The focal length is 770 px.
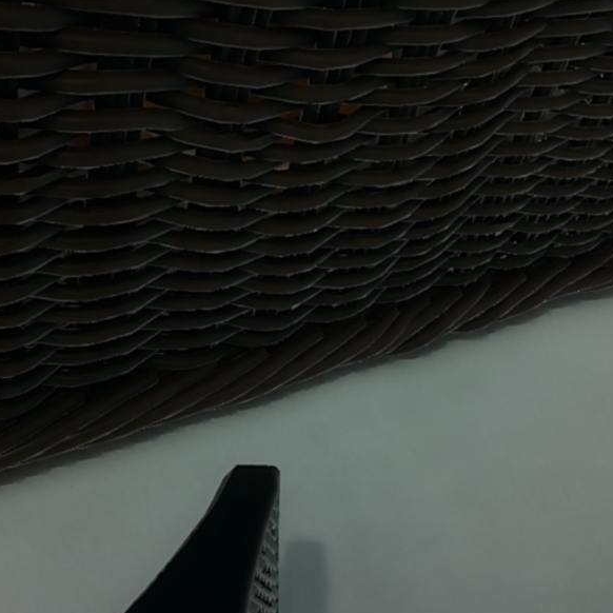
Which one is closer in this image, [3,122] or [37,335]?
[3,122]

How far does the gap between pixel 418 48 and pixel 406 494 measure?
0.098 metres

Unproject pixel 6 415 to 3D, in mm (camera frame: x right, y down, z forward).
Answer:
(-56, 20, 146)

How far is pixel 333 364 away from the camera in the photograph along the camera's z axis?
0.184 metres

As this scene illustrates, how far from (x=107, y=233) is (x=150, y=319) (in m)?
0.028

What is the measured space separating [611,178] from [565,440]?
0.231 ft

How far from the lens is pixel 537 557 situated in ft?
0.583

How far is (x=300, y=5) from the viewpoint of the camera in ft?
0.407

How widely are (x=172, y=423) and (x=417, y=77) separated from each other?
0.090 meters

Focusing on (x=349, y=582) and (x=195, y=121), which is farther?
(x=349, y=582)

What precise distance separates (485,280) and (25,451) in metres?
0.124

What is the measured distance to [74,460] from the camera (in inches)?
6.30

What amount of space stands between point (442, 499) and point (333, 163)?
0.083 m

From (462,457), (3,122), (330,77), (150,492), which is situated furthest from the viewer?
(462,457)

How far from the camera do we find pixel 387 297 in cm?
19.1

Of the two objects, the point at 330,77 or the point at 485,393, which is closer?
the point at 330,77

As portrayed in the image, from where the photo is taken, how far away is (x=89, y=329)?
0.475 ft

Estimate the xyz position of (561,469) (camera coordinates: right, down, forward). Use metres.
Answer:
(0.064, 0.041, 0.195)

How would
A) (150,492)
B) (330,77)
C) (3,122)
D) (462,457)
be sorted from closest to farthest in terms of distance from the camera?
(3,122) → (330,77) → (150,492) → (462,457)

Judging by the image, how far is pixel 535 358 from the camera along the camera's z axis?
21.6 centimetres

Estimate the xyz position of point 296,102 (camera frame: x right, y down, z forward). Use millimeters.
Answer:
(-2, -36, 136)

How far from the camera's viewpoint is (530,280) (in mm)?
216

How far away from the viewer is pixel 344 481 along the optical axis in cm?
17.5
